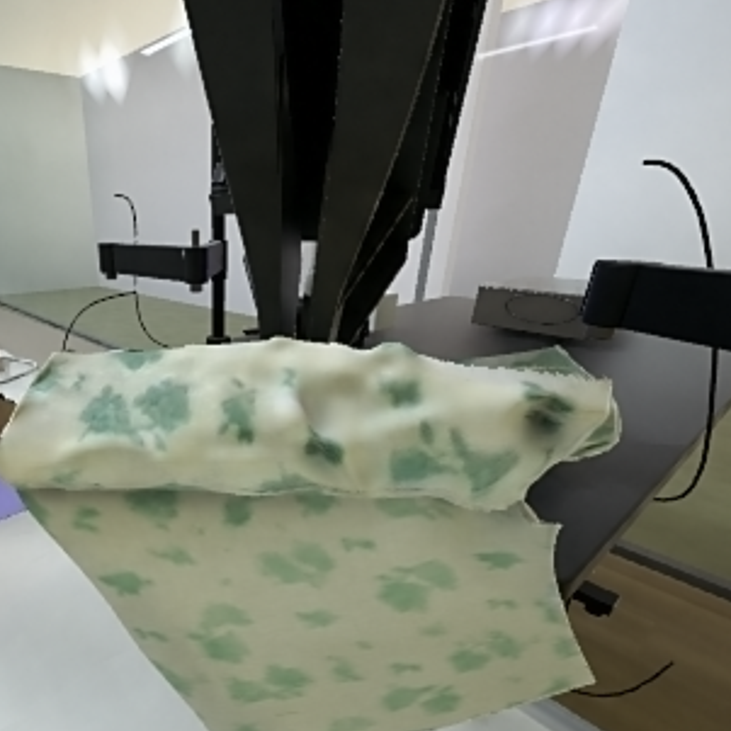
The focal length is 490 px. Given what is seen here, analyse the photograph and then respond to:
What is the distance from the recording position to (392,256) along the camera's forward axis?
0.613 feet

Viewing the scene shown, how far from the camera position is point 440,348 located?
1032 millimetres

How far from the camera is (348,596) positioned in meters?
0.148

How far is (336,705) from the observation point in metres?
0.158

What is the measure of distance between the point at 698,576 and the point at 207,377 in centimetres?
191.7

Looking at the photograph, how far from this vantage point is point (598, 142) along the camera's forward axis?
172.3 cm

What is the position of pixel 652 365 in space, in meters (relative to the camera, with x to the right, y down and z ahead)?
(0.413, 0.026, 1.026)

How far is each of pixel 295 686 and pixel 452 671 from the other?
2.30 inches

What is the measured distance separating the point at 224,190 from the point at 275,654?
162mm

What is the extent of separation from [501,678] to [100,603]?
247mm

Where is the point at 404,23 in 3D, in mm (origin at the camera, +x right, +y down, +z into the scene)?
(2, -67, 120)

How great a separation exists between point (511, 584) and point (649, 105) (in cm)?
172.5

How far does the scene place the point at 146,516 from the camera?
113mm

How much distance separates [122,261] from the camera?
723 mm

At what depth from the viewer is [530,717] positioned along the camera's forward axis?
28.1 cm

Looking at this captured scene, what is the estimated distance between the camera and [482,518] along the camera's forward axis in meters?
0.160

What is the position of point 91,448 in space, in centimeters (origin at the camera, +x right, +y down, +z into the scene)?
(-6.5, 1.9, 9.9)
